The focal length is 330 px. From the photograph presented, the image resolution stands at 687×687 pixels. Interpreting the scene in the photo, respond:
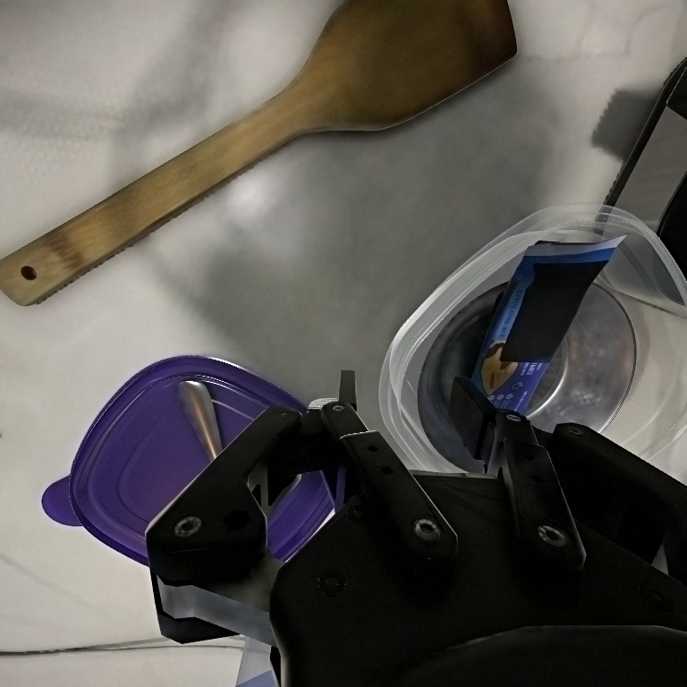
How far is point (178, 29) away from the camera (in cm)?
15.7

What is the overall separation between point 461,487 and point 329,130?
0.18m

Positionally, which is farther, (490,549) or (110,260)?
(110,260)

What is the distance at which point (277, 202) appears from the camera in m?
0.18

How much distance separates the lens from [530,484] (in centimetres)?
7.9

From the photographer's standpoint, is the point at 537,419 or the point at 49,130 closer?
the point at 49,130

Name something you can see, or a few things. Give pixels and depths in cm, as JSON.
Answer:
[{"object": "thin cord", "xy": [9, 657], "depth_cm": 26.6}, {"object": "silver fork", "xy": [197, 394], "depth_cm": 20.5}, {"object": "blue packet", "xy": [523, 321], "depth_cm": 17.4}, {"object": "wooden spatula", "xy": [375, 57], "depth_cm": 16.2}]

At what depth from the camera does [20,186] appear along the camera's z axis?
17.0 centimetres

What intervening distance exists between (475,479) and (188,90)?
21.2cm

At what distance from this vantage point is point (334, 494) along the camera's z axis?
0.11 meters

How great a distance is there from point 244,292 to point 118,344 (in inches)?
3.30

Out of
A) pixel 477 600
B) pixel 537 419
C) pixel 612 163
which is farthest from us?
pixel 537 419

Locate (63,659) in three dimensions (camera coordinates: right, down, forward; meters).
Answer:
(-0.236, 0.267, 0.278)

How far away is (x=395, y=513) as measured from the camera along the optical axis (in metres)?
0.07

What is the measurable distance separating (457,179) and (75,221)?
0.680 feet

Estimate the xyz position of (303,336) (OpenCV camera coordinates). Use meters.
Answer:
(-0.025, -0.004, 0.209)

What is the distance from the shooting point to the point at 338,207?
0.614 ft

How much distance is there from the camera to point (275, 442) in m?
0.10
